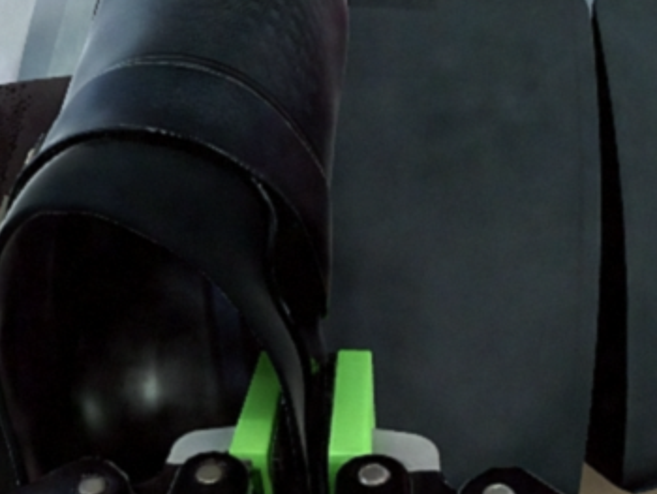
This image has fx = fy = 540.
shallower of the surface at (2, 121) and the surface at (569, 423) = The surface at (569, 423).
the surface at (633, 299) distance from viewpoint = 8.4 in.
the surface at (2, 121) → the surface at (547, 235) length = 23.7 in.
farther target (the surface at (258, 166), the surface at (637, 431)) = The surface at (637, 431).
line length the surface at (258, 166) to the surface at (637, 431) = 8.7 in.
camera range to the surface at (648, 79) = 8.4 in.
